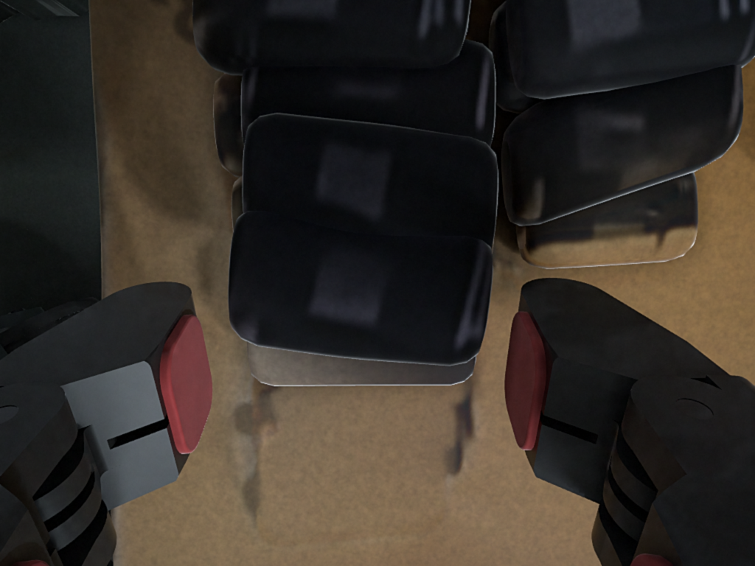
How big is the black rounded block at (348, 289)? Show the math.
Real size ≈ 7.4 cm
Edges: (228, 275), (489, 307)
Size in pixels = √((489 - 228)² + (307 - 275)²) = 263 px
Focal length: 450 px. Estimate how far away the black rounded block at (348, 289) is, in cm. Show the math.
Distance from the camera = focal length × real size / size in pixels = 450 × 7.4 / 263 = 12.7 cm
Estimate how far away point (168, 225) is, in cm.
18.0
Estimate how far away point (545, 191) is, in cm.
14.8
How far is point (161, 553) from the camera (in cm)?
19.1
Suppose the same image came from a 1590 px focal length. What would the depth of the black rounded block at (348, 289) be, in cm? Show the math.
Distance from the camera = focal length × real size / size in pixels = 1590 × 7.4 / 263 = 44.7 cm
